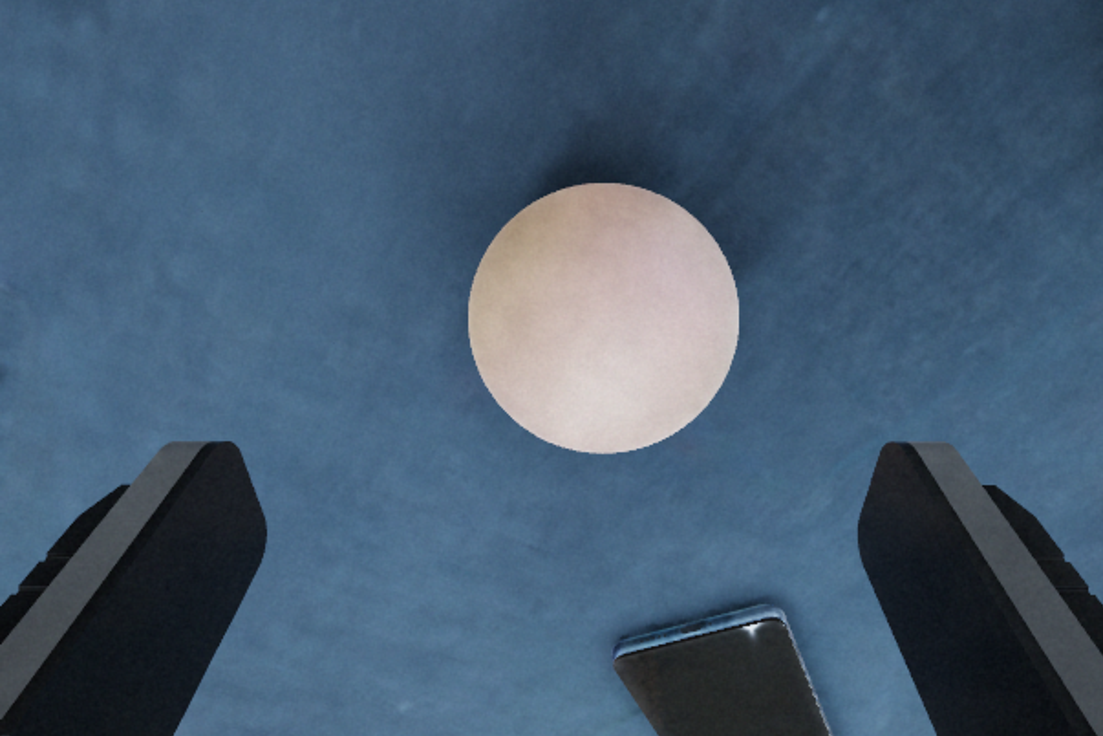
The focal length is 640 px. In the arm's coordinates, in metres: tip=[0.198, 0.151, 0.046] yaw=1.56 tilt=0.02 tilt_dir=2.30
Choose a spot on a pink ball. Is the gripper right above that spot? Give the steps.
Pink ball: pixel (606, 357)
Where the gripper would land: (565, 332)
Gap right in the picture: about 0.008 m
Gap up in the picture: about -0.004 m
Picture right, in the arm's axes = (cos(yaw), sin(yaw)) = (cos(1.56), sin(1.56)) = (0.011, 1.000)
Picture up, in the arm's axes = (-sin(yaw), cos(yaw)) = (-1.000, 0.011)
Move = gap right * picture right + gap up * picture up = 0.008 * (0.011, 1.000) + (-0.004) * (-1.000, 0.011) = (0.004, 0.008) m
New position = tip + move = (0.198, 0.151) + (0.004, 0.008) = (0.202, 0.159) m
Length of the move = sqrt(0.004^2 + 0.008^2) = 0.009 m
Lined up (within 0.02 m)? 0.009 < 0.02, so yes
